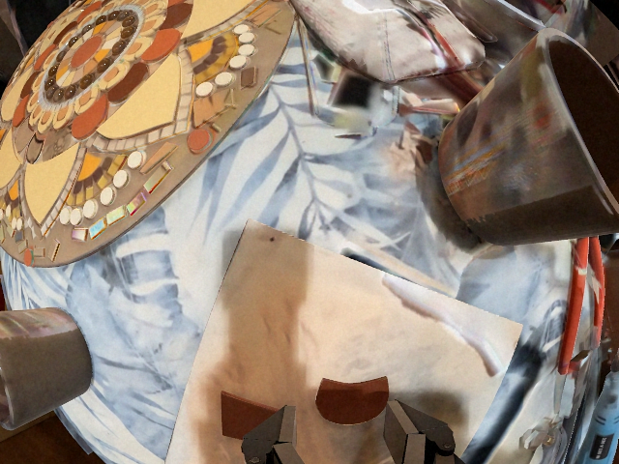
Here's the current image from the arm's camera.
Q: Need the closer of the mandala mosaic board seen at [128, 180] and the brown cup seen at [536, 163] to the camera.
A: brown cup
Q: What is the distance between the camera and the skewer seen at [305, 47]? Report lengths in millimeters. Number only.
A: 190
Q: Please verify whether the lens is less than 300 millimeters from the spot at pixel [458, 182].
A: Yes.
Q: Tell me whether the spot at pixel [485, 30] is closer to the camera than the spot at pixel [459, 136].
A: No.
Q: Report the point-to-point distance between the mandala mosaic board seen at [128, 180] and the skewer seen at [305, 47]. Report lengths in millimeters. Number only.
A: 176
Q: Work out how much farther the spot at pixel [420, 76] lies from the camera than the spot at pixel [344, 340] does. Report lengths in millimeters. Number only.
A: 28
